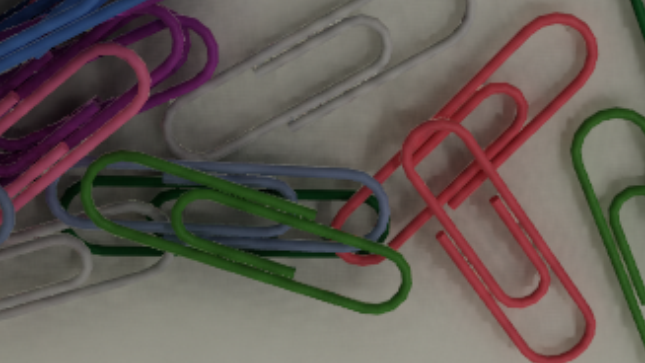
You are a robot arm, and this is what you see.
<question>Range to the pink paper clip seen at (x=32, y=99)?</question>
<answer>Somewhere near 117mm.</answer>
<question>Please report the distance between the lens and the spot at (x=557, y=12).</question>
<answer>Depth: 119mm.</answer>
<question>Please determine how far apart the spot at (x=557, y=12) and the pink paper clip seen at (x=32, y=99) are.</question>
<answer>Around 46mm, point to point.</answer>
<question>Camera distance of the spot at (x=89, y=18)?</question>
<answer>Approximately 109mm.</answer>
